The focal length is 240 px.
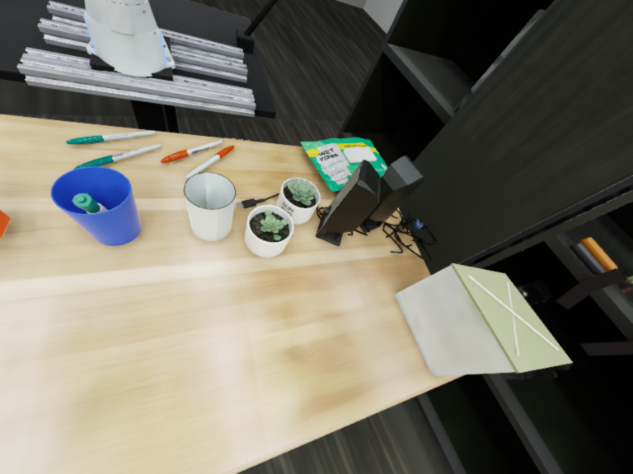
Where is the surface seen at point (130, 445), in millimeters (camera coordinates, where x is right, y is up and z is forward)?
(-206, -232, 269)

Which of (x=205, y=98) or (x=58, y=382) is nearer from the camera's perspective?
(x=58, y=382)

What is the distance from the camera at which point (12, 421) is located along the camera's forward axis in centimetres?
25.0

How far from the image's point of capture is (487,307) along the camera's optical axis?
13.64 inches

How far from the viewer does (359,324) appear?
1.420 feet

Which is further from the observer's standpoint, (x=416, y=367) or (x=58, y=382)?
(x=416, y=367)

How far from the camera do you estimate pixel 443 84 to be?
960 mm

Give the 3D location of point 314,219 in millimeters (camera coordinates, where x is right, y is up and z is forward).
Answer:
(-4, 38, 520)

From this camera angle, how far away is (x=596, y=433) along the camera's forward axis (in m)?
0.888

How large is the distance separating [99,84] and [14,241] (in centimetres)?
46.0

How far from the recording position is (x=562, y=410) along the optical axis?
0.889 metres

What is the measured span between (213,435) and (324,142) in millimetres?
585

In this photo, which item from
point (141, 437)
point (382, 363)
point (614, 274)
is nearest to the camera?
point (141, 437)

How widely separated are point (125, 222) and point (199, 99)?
49.3 centimetres

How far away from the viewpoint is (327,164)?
0.577m

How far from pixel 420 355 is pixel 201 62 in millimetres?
977

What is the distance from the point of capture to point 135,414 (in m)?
0.282
